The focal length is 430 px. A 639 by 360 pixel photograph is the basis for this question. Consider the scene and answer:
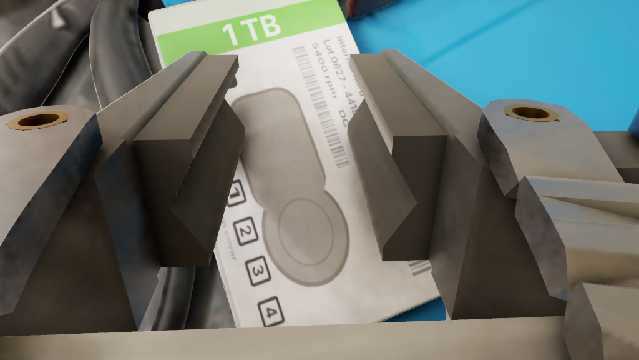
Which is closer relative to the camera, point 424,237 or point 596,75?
point 424,237

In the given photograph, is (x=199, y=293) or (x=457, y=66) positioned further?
(x=457, y=66)

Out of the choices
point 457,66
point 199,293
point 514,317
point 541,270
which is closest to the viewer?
point 541,270

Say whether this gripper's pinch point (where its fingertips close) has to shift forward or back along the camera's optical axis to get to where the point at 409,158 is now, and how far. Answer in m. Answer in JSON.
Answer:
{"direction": "back", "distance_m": 0.049}

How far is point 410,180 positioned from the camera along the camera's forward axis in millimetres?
61

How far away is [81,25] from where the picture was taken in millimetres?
129

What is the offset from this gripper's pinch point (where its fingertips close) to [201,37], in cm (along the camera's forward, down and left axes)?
(1.9, -2.2, 2.9)

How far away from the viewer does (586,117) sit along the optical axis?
13.7 centimetres

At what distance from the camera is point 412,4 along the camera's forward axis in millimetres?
145

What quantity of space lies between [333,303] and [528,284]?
6.1 cm

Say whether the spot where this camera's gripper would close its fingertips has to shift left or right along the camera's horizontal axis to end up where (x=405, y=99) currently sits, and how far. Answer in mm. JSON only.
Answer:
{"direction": "right", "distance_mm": 21}

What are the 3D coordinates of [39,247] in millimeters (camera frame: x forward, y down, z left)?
(33, 5, 21)

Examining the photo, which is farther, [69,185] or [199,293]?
[199,293]

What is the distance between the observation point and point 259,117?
12.1cm

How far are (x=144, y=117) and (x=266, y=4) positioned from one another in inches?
3.26

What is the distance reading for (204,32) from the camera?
128 millimetres

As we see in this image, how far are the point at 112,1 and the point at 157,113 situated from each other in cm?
8.6

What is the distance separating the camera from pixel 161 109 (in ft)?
0.222

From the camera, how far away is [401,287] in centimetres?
11.0

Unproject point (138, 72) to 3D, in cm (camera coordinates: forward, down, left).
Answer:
(12.4, -3.1, 5.3)

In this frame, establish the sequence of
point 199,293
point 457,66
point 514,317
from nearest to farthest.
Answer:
point 514,317, point 199,293, point 457,66

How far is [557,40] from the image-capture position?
0.472 ft

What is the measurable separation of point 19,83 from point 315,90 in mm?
84

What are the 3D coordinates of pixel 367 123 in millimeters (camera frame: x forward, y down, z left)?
(100, -13, -11)

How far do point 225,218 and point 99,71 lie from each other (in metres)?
0.058

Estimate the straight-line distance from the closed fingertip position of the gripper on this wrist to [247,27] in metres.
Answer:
0.036
